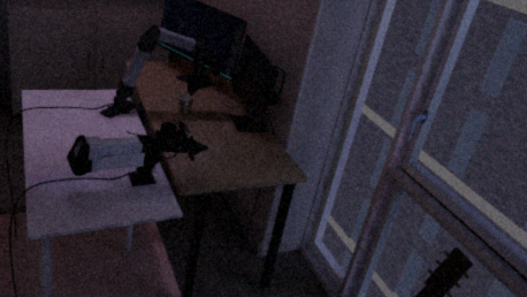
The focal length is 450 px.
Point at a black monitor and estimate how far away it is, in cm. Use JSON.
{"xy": [247, 91], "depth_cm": 236.3}
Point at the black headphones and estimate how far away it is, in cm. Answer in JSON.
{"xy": [274, 97], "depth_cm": 214.1}
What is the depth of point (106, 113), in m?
2.204
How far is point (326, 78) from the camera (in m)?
2.227
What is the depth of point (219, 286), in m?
2.373
